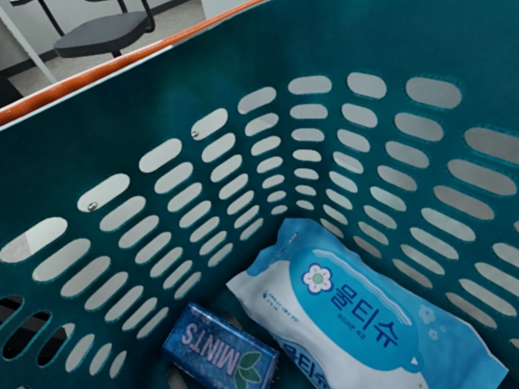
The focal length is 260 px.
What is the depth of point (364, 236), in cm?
19.8
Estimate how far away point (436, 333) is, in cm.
14.6
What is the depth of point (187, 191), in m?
0.317
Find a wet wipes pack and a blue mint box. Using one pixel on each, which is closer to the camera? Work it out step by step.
Wet wipes pack: pixel (395, 352), depth ≈ 14.0 cm
Blue mint box: pixel (186, 346), depth ≈ 18.7 cm
Compare the depths: 14.0 < 18.7
Answer: wet wipes pack
